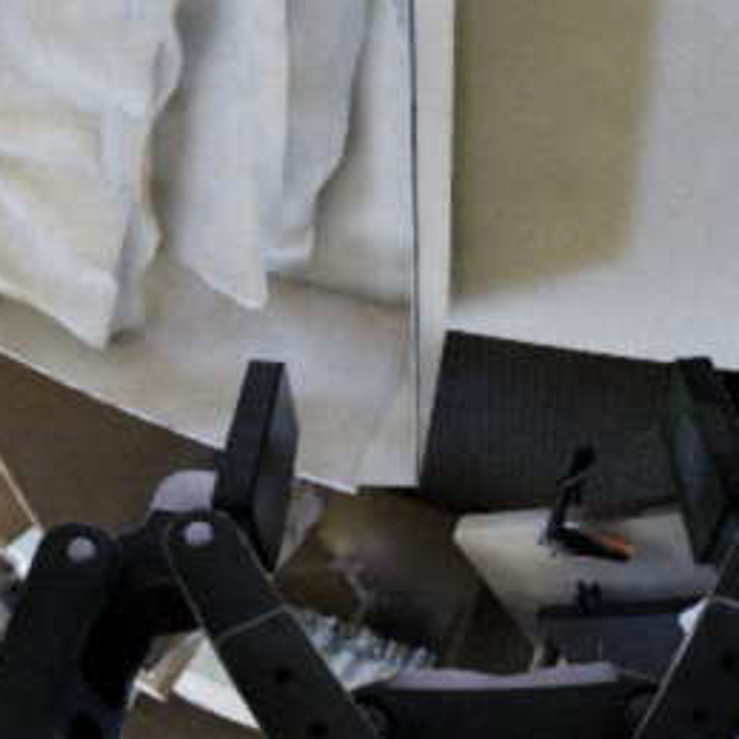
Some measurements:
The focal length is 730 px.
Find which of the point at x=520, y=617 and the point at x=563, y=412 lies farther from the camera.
the point at x=563, y=412
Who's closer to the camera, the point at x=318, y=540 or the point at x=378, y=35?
the point at x=378, y=35
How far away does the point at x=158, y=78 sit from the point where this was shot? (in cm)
30.0 cm
